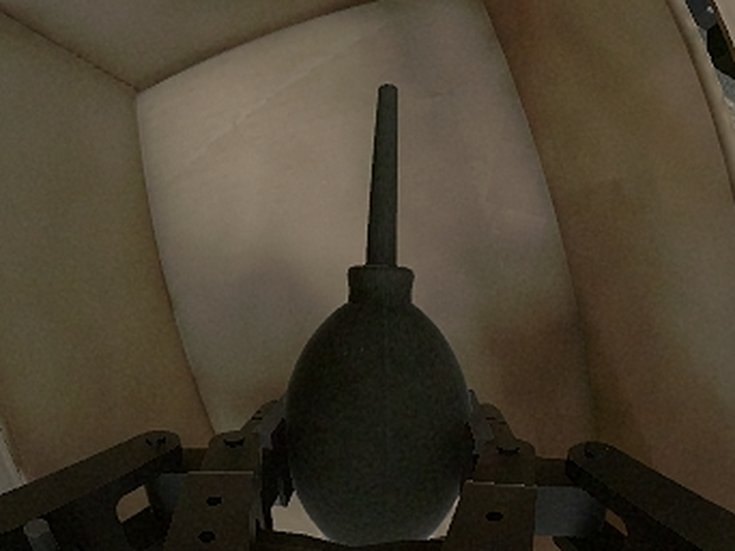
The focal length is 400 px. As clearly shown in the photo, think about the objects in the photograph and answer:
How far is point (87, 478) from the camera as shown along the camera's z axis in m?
0.060

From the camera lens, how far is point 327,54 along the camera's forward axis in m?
0.187

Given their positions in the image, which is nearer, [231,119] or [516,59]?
[516,59]

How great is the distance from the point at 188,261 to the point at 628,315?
0.686 feet

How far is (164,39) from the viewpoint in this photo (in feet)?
0.534

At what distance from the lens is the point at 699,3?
283 millimetres

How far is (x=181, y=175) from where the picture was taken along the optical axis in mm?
201

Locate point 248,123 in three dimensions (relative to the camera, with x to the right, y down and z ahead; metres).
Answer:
(-0.063, -0.077, 0.194)

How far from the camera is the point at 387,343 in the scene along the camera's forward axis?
0.305ft

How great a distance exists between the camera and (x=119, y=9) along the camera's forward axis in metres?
0.127

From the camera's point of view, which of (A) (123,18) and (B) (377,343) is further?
(A) (123,18)

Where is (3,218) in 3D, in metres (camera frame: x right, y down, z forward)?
(-0.130, -0.017, 0.102)

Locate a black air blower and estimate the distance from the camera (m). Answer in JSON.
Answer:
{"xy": [349, 422], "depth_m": 0.086}

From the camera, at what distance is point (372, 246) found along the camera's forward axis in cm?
10.7

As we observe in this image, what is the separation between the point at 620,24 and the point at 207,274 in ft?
0.683

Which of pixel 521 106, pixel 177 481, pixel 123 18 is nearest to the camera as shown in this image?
pixel 177 481

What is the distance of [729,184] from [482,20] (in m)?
0.163

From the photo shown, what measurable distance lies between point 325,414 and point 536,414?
14.7cm
